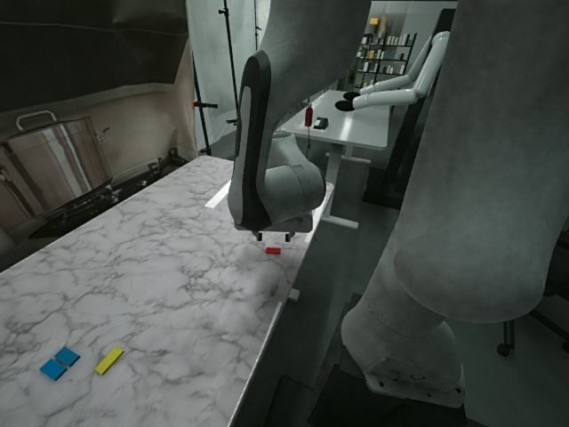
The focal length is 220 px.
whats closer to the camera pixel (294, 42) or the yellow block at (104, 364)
pixel (294, 42)
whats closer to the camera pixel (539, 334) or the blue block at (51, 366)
blue block at (51, 366)
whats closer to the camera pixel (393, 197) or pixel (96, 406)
pixel (96, 406)
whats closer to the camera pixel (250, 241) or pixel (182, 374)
pixel (182, 374)
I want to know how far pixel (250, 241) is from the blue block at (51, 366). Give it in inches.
18.4
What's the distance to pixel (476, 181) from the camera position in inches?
6.4
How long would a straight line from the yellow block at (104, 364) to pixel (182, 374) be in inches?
5.9
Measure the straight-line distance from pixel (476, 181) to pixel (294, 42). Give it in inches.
8.2
